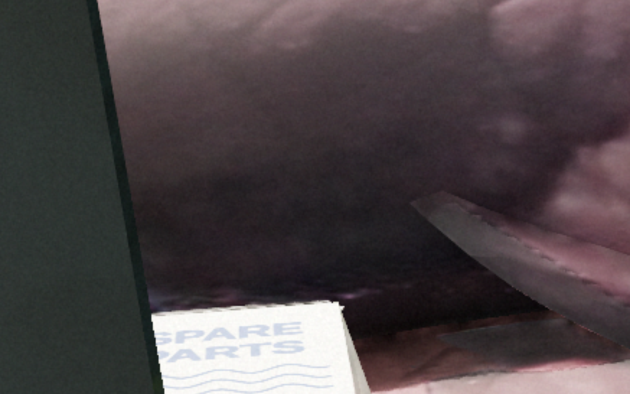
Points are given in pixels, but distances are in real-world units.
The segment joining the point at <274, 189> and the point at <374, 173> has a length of 27 mm.
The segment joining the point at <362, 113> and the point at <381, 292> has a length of 53 mm.
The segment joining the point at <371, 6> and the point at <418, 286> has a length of 78 mm.
